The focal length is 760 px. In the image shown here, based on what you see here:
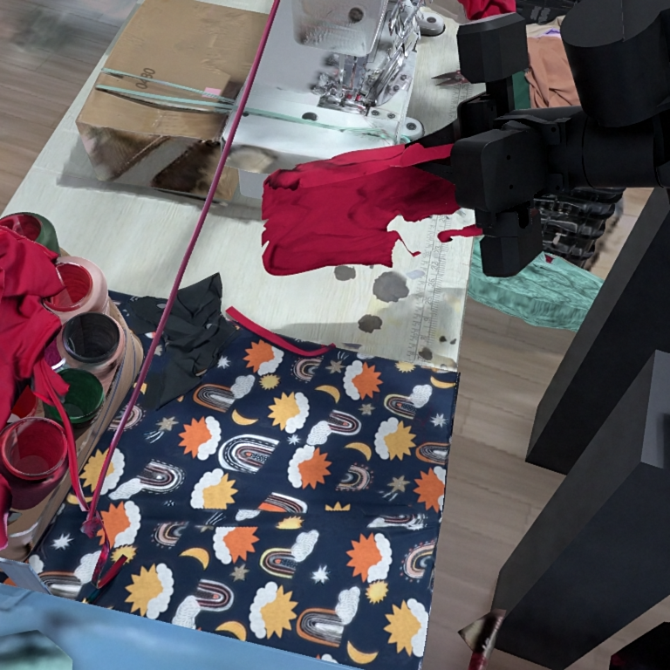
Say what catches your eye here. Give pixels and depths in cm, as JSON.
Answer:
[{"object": "red fabric garment", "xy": [353, 185], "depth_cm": 66.5}, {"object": "black fabric scraps", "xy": [190, 353], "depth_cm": 77.0}]

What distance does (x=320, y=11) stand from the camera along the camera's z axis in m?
0.74

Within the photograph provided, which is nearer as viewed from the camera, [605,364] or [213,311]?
[213,311]

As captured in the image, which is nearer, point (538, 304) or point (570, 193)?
point (538, 304)

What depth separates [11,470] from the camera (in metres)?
0.55

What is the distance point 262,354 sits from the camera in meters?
0.79

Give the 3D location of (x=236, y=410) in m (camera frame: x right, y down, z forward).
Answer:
(-0.096, 0.074, 0.746)

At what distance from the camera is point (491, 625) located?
43.32 inches

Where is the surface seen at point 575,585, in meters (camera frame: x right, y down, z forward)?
(0.323, 0.337, 1.023)

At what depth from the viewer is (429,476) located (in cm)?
71.6

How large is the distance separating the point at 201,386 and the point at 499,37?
16.90 inches

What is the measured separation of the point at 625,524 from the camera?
0.84 meters

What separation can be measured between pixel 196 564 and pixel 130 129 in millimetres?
479

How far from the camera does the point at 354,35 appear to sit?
0.76 m

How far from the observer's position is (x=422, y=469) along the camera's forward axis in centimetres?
71.9

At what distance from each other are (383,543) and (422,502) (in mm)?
55

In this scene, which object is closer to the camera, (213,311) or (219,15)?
(213,311)

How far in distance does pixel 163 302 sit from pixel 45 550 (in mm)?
277
